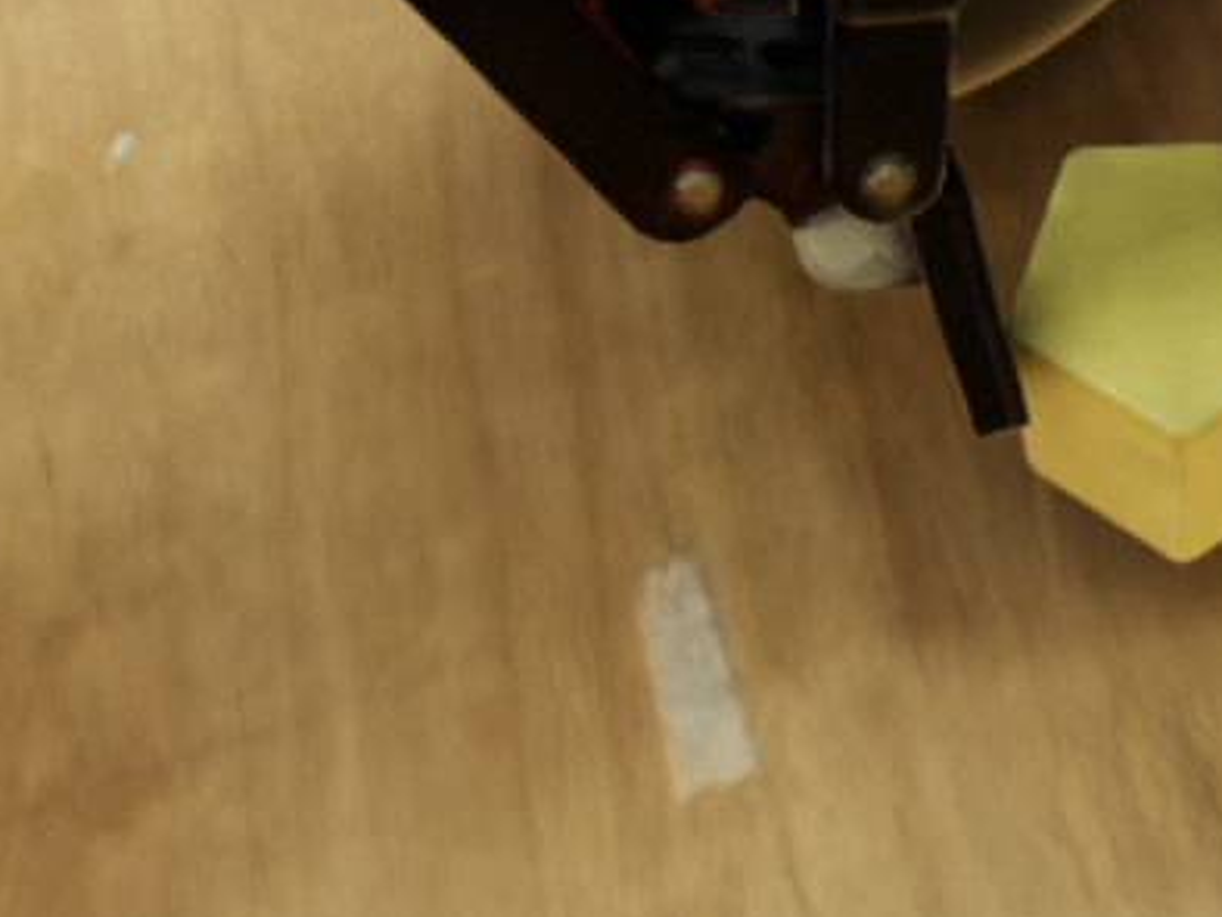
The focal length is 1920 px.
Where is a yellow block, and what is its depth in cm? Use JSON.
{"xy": [1183, 334], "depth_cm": 21.9}
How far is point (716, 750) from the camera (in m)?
0.301
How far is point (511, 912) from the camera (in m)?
0.300
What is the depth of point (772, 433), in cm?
32.2
